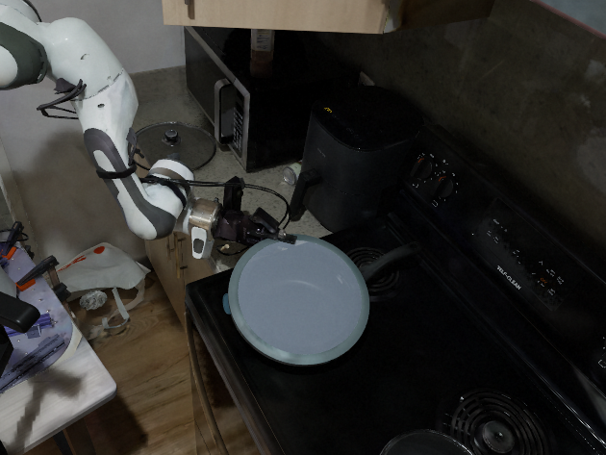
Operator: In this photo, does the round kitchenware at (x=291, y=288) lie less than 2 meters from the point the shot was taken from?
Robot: Yes.
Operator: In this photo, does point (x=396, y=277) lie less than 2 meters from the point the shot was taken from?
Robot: Yes.
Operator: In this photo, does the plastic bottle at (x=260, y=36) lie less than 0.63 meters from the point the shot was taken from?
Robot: No.
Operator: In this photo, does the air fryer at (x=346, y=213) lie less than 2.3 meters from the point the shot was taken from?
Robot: Yes.
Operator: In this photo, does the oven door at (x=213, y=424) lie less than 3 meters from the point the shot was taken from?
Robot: Yes.
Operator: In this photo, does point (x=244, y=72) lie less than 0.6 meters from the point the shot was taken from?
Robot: No.
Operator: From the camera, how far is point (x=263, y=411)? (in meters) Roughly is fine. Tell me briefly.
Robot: 1.0 meters or so.
